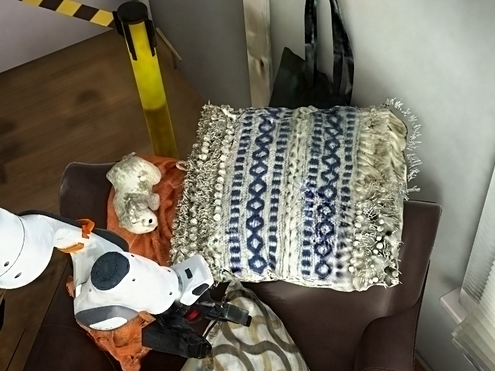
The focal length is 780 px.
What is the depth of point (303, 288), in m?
1.734
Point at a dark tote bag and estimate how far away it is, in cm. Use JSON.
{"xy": [291, 75], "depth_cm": 217.2}
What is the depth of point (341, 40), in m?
1.877
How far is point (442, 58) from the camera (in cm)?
159.6
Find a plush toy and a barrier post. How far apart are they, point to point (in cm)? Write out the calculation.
Plush toy: pixel (126, 172), depth ~ 164.4 cm
Barrier post: pixel (157, 117), depth ~ 203.2 cm
Gap across the image ~ 18.7 cm
Depth gap = 203.2 - 164.4 = 38.8 cm
Total distance = sqrt(gap across the image**2 + depth gap**2) = sqrt(18.7**2 + 38.8**2) = 43.1 cm
